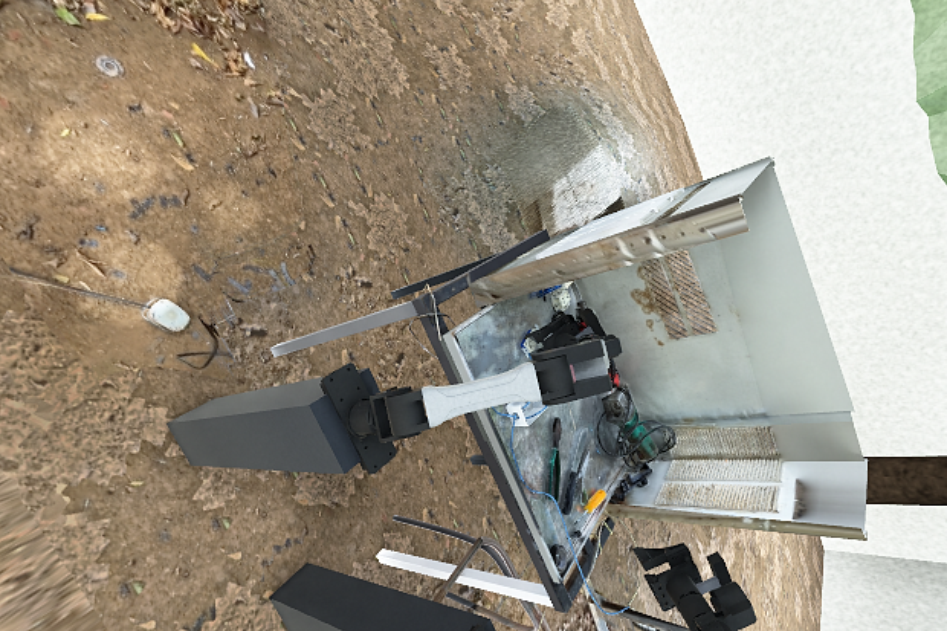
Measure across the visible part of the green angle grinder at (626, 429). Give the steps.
Real span ≈ 24.1 cm
Opposite edges: (603, 406), (656, 457)
Span in pixels = √((656 - 603)² + (457 - 406)²) = 74 px
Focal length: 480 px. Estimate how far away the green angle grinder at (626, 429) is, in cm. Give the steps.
Depth = focal length × real span / span in pixels = 480 × 24.1 / 74 = 156.3 cm
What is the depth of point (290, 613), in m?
1.384
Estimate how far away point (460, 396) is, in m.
0.801
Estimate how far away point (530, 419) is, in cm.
120.5
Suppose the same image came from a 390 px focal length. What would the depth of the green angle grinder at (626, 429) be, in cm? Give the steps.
Depth = focal length × real span / span in pixels = 390 × 24.1 / 74 = 127.0 cm
